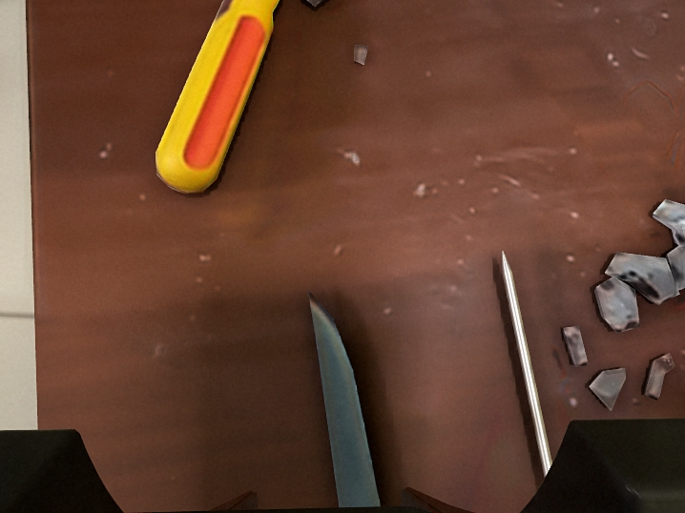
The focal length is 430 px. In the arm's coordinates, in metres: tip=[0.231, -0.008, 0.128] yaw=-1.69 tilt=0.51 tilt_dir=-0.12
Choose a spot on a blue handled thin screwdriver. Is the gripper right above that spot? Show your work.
Blue handled thin screwdriver: pixel (535, 419)
Spot straight below the gripper: (329, 451)
Gap right in the image ≈ 0.092 m
Gap up in the image ≈ 0.014 m
Image right, in the arm's axes = (cos(yaw), sin(yaw)) = (cos(-1.69), sin(-1.69)) = (-0.119, -0.993)
Image up, in the arm's axes = (-sin(yaw), cos(yaw)) = (0.993, -0.119)
Move = gap right × image right + gap up × image up = 0.092 × (-0.119, -0.993) + 0.014 × (0.993, -0.119) = (0.003, -0.093) m
Goal = tip + move = (0.231, -0.008) + (0.003, -0.093) = (0.234, -0.101) m
Distance to move = √(0.003² + (-0.093)²) = 0.093 m
Lined up (within 0.02 m)? 0.093 ≥ 0.02, so no
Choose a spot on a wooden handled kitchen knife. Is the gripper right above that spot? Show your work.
Wooden handled kitchen knife: pixel (348, 482)
Spot straight below the gripper: (329, 451)
Gap right in the image ≈ 0.008 m
Gap up in the image ≈ -0.011 m
Image right, in the arm's axes = (cos(yaw), sin(yaw)) = (cos(-1.69), sin(-1.69)) = (-0.119, -0.993)
Image up, in the arm's axes = (-sin(yaw), cos(yaw)) = (0.993, -0.119)
Move = gap right × image right + gap up × image up = 0.008 × (-0.119, -0.993) + (-0.011) × (0.993, -0.119) = (-0.012, -0.007) m
Goal = tip + move = (0.231, -0.008) + (-0.012, -0.007) = (0.219, -0.015) m
Distance to move = √((-0.012)² + (-0.007)²) = 0.014 m
Lined up (within 0.02 m)? 0.014 < 0.02, so yes
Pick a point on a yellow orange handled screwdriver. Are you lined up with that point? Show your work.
Yellow orange handled screwdriver: pixel (214, 127)
Spot straight below the gripper: (329, 451)
Gap right in the image ≈ -0.053 m
Gap up in the image ≈ 0.149 m
Image right, in the arm's axes = (cos(yaw), sin(yaw)) = (cos(-1.69), sin(-1.69)) = (-0.119, -0.993)
Image up, in the arm's axes = (-sin(yaw), cos(yaw)) = (0.993, -0.119)
Move = gap right × image right + gap up × image up = -0.053 × (-0.119, -0.993) + 0.149 × (0.993, -0.119) = (0.154, 0.035) m
Goal = tip + move = (0.231, -0.008) + (0.154, 0.035) = (0.385, 0.027) m
Distance to move = √(0.154² + 0.035²) = 0.158 m
Lined up (within 0.02 m)? 0.158 ≥ 0.02, so no
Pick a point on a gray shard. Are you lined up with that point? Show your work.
Gray shard: pixel (624, 265)
Spot straight below the gripper: (329, 451)
Gap right in the image ≈ 0.146 m
Gap up in the image ≈ 0.084 m
Image right, in the arm's axes = (cos(yaw), sin(yaw)) = (cos(-1.69), sin(-1.69)) = (-0.119, -0.993)
Image up, in the arm's axes = (-sin(yaw), cos(yaw)) = (0.993, -0.119)
Move = gap right × image right + gap up × image up = 0.146 × (-0.119, -0.993) + 0.084 × (0.993, -0.119) = (0.066, -0.155) m
Goal = tip + move = (0.231, -0.008) + (0.066, -0.155) = (0.297, -0.163) m
Distance to move = √(0.066² + (-0.155)²) = 0.168 m
Lined up (within 0.02 m)? 0.168 ≥ 0.02, so no
